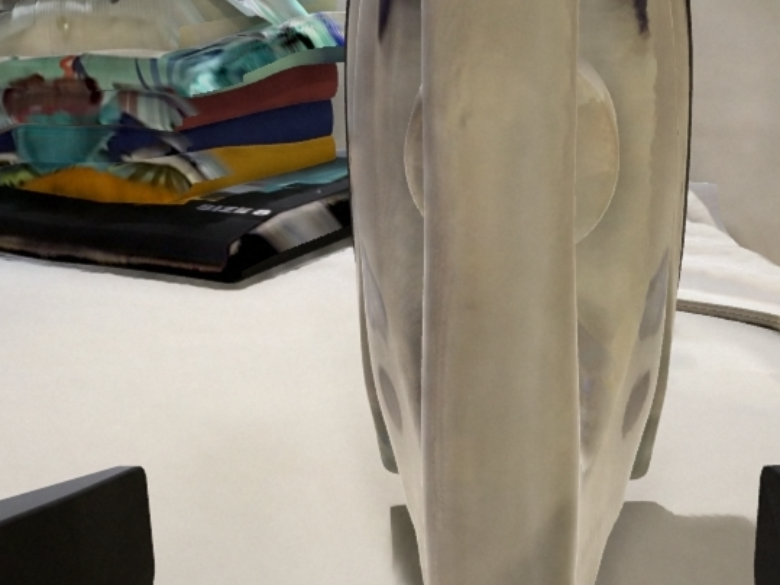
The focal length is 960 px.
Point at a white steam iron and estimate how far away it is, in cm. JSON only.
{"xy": [563, 77], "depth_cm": 14.7}
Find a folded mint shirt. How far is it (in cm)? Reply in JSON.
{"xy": [210, 62], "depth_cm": 53.9}
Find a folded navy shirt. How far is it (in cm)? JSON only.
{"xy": [242, 129], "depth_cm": 60.5}
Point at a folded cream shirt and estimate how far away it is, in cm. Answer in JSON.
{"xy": [143, 10], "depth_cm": 54.7}
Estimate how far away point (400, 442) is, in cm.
25.3
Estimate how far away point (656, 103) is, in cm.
22.0
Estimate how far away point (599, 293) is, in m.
0.228
